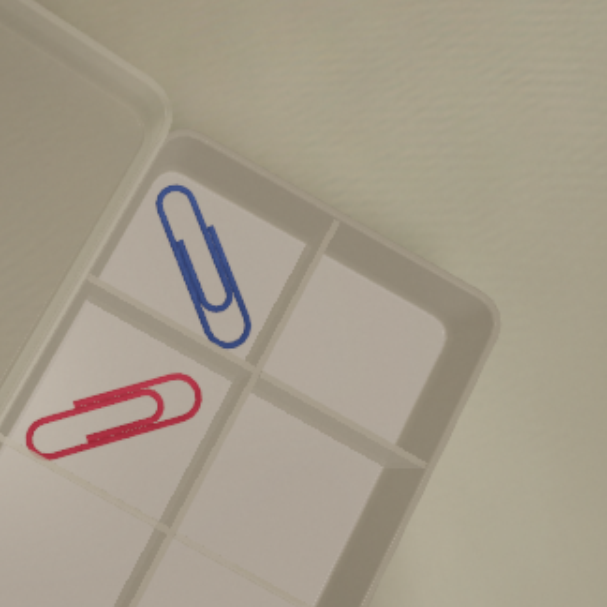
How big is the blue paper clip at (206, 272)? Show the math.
Physical size ≈ 2.8 cm
Edges: (172, 185), (235, 346)
Apparent size = √((235 - 172)² + (346 - 185)²) = 173 px
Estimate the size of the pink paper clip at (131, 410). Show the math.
Physical size ≈ 2.8 cm
Edges: (26, 440), (200, 391)
Apparent size = √((200 - 26)² + (440 - 391)²) = 181 px
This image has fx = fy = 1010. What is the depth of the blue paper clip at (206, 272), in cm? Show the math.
Depth = focal length · physical size / apparent size = 1010 · 2.8 / 173 = 16.3 cm
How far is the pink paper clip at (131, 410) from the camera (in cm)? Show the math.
Depth = focal length · physical size / apparent size = 1010 · 2.8 / 181 = 15.6 cm
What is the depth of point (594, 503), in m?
0.164
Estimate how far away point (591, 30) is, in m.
0.177
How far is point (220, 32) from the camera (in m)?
0.170
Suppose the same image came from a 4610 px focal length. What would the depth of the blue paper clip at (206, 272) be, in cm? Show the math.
Depth = focal length · physical size / apparent size = 4610 · 2.8 / 173 = 74.6 cm
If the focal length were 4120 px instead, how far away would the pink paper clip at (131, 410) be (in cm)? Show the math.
Depth = focal length · physical size / apparent size = 4120 · 2.8 / 181 = 63.7 cm
